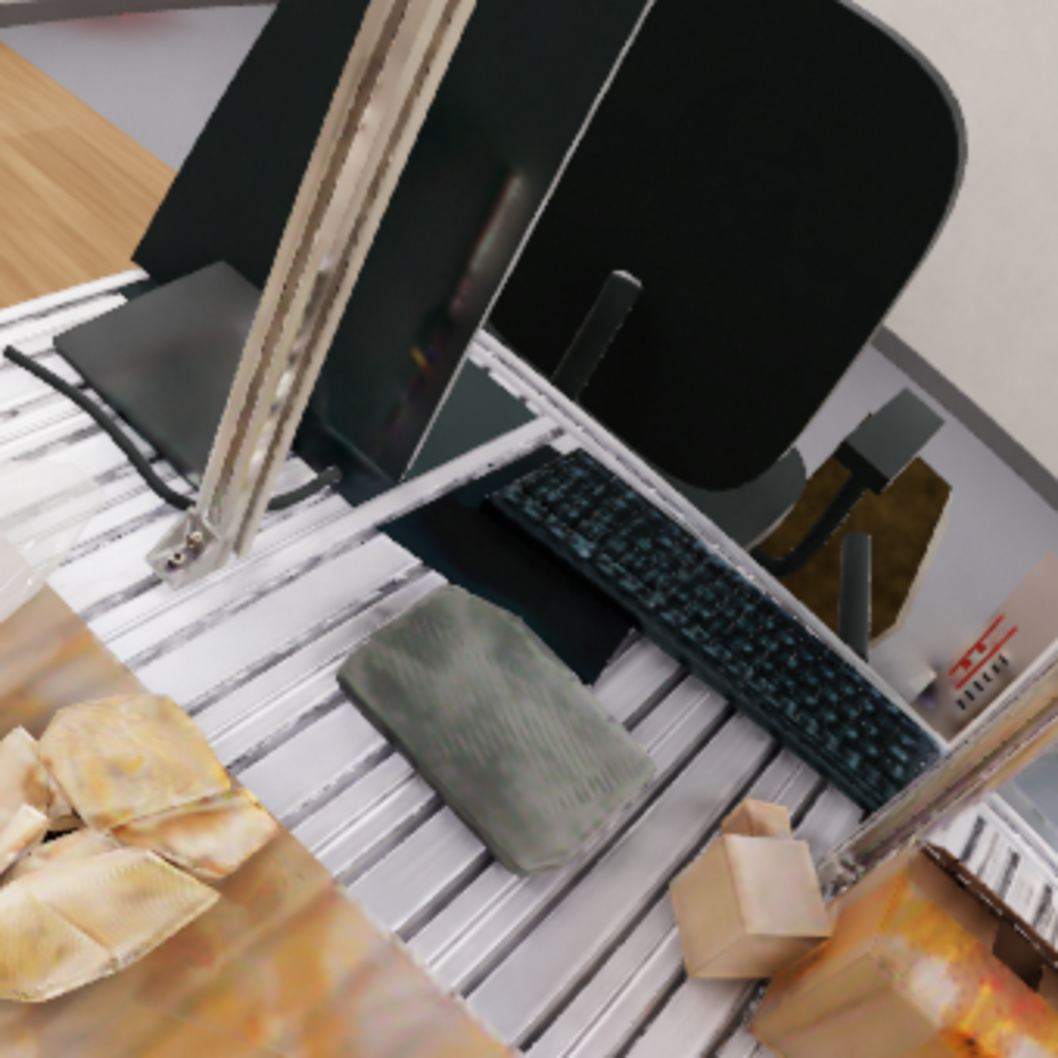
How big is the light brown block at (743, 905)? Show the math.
True size ~ 8.2 cm
Edge pixels: (675, 920), (821, 890)
Apparent size = sqrt((821 - 675)**2 + (920 - 890)**2) = 149 px
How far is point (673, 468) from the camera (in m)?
1.171
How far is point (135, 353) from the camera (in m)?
0.679
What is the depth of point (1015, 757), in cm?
51.7
